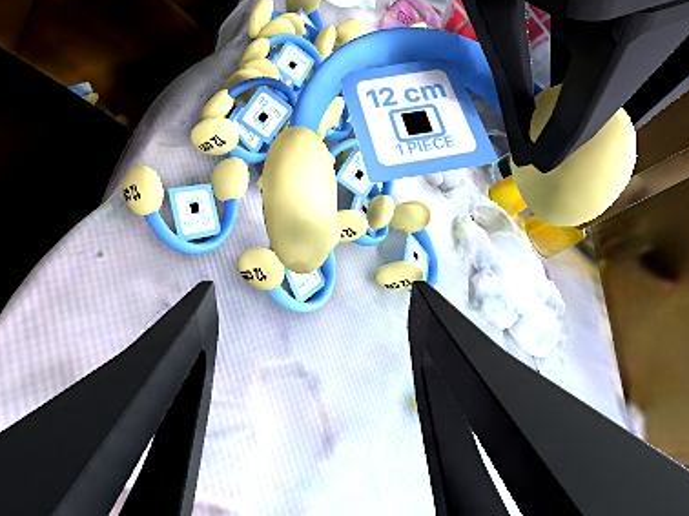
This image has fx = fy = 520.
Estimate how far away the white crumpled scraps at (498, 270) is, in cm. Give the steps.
Real size ≈ 22.5 cm
Edge pixels: (464, 214), (561, 374)
Size in pixels = √((561 - 464)² + (374 - 214)²) = 187 px
Depth = focal length × real size / size in pixels = 520 × 22.5 / 187 = 62.6 cm
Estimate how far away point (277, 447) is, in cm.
41.1
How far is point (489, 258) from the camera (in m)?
0.655
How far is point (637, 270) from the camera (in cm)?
79.0
